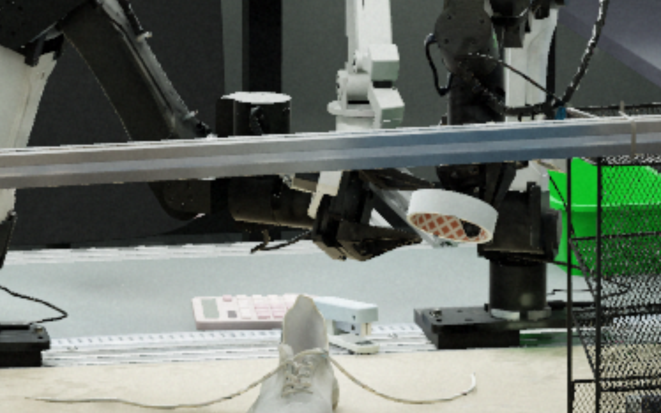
(1) Give an estimate of the distance between the white tape roll near (437,203) and the pink calculator near (228,309).
A: 3.6 ft
B: 6.6 ft
C: 2.0 ft
D: 12.1 ft
Solution: C
(2) Checking: how far is the white tape roll near (437,203) from my camera right now?
A: 22.5 ft
B: 14.4 ft
Solution: B
(3) Identify the one closer to the camera: the point at (177,29) or the pink calculator near (228,309).
A: the point at (177,29)
B: the pink calculator near (228,309)
Solution: B
